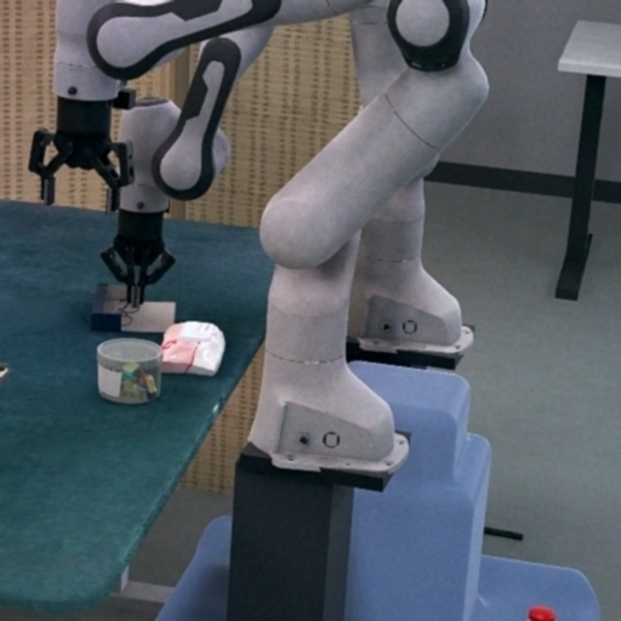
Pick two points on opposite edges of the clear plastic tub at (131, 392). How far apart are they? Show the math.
True size ~ 9.1 cm
Opposite edges: (98, 382), (159, 384)
Size in pixels = sqrt((159 - 98)**2 + (384 - 382)**2) = 61 px
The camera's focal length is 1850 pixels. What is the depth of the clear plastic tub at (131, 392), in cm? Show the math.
Distance from the camera = focal length * true size / size in pixels = 1850 * 9.1 / 61 = 276.0 cm
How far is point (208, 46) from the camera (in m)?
2.83
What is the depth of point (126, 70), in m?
2.38
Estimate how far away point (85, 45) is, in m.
2.47
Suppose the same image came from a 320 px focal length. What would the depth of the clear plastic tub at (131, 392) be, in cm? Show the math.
Distance from the camera = focal length * true size / size in pixels = 320 * 9.1 / 61 = 47.7 cm
